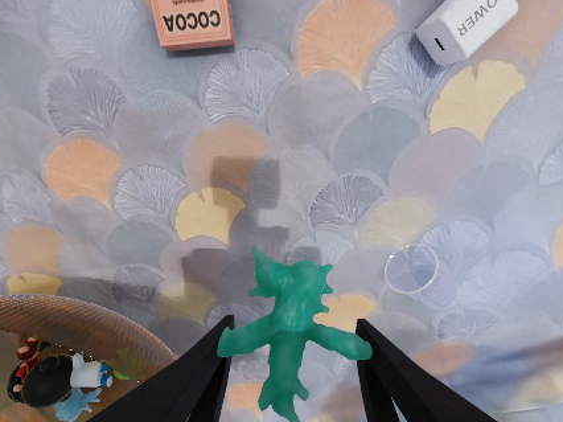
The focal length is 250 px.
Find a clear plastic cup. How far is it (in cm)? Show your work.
Location: (434, 295)
Opposite edges: (413, 298), (435, 254)
Size in pixels = sqrt((435 - 413)^2 + (298 - 254)^2) = 49 px
Physical size: about 3.6 cm
Distance from the camera = focal length * physical size / size in pixels = 250 * 3.6 / 49 = 18.4 cm
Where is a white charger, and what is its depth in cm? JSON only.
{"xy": [442, 40], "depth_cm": 13.2}
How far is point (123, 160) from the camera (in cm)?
17.7
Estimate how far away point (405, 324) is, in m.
0.22
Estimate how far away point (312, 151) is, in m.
0.17
